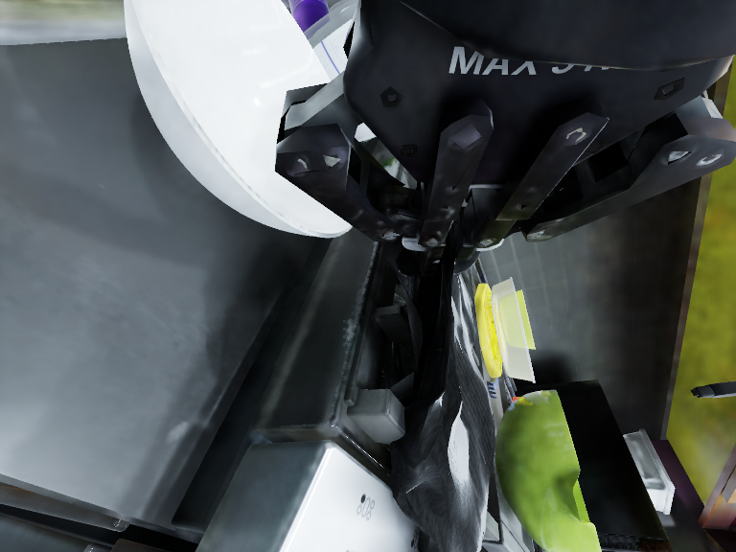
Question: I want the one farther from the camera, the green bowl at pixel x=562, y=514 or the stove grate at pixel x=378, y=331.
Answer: The green bowl.

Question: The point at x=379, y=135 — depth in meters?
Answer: ~0.079 m.

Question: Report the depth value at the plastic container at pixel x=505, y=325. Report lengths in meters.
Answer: ~0.469 m.

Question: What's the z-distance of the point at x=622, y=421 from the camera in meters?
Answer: ~1.115 m.

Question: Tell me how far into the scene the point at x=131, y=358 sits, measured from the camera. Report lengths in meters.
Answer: ~0.141 m.

